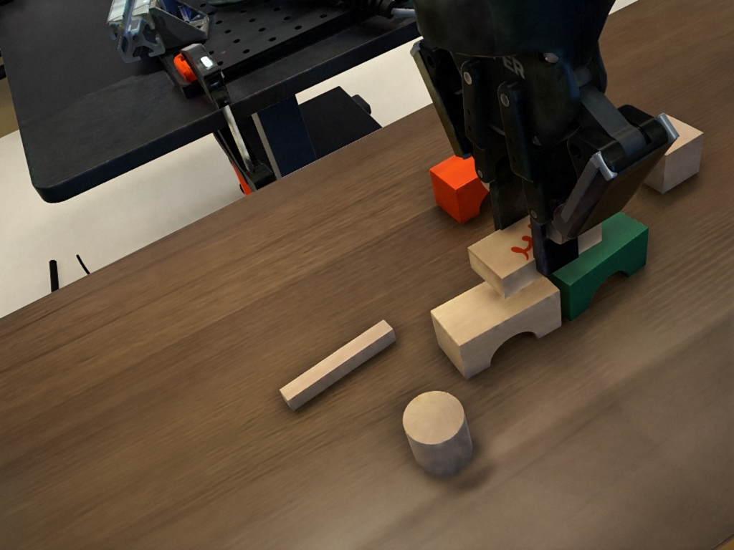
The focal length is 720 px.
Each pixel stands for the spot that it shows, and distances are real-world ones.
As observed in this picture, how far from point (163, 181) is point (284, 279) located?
1474 mm

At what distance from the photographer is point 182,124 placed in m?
0.581

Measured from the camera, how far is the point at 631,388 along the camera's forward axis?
1.155 feet

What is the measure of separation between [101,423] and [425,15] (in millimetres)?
293

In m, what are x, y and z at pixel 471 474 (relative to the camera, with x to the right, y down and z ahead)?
(0.049, 0.095, 0.339)

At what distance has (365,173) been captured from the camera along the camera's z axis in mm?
519

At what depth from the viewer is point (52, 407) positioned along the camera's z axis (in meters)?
0.427

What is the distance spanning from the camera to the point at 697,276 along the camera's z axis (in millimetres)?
390

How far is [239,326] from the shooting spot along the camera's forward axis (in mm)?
440

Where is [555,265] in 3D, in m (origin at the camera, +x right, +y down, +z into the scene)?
(0.090, -0.005, 0.342)

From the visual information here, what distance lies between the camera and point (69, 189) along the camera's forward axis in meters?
0.566

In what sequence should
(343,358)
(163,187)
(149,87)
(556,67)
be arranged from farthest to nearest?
(163,187) > (149,87) > (343,358) > (556,67)

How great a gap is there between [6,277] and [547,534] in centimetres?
168.5

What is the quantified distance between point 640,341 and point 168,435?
0.845ft

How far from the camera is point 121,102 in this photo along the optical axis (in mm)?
628

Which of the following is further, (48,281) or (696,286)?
(48,281)

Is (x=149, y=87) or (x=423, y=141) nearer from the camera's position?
(x=423, y=141)
